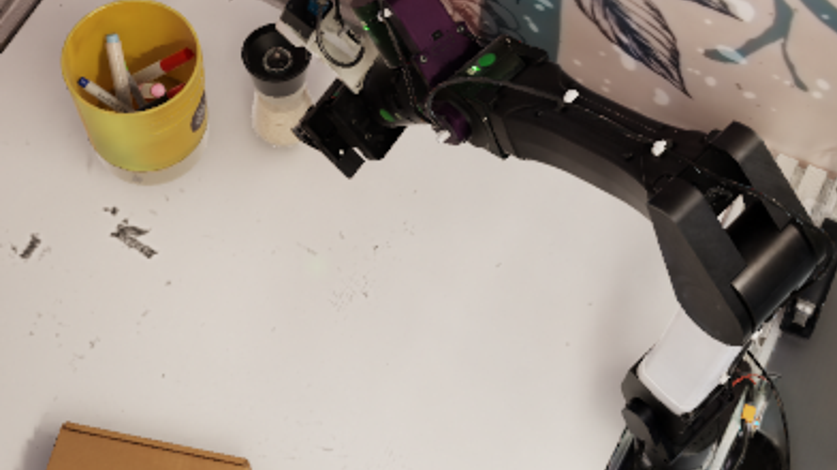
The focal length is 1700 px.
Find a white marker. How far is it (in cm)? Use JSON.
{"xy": [118, 58], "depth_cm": 153.6}
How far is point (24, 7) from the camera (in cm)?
169.4
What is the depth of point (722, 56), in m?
1.563
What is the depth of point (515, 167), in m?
1.633
